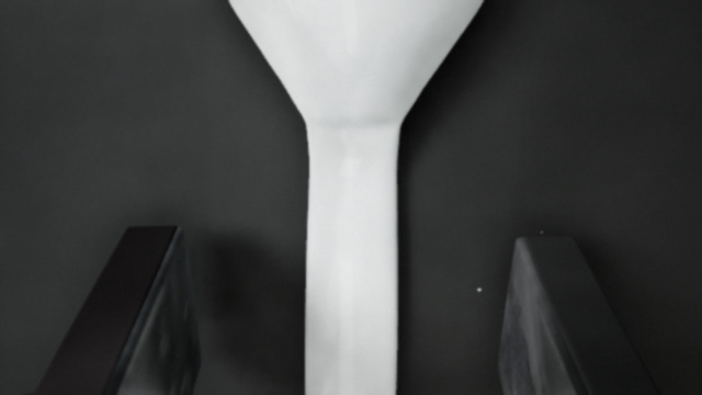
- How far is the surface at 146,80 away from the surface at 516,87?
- 43 mm
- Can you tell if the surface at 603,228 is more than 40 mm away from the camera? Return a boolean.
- true
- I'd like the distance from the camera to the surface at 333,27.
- 65 mm
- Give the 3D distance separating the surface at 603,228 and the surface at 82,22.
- 68 mm
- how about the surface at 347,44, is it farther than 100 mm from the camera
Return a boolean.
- false
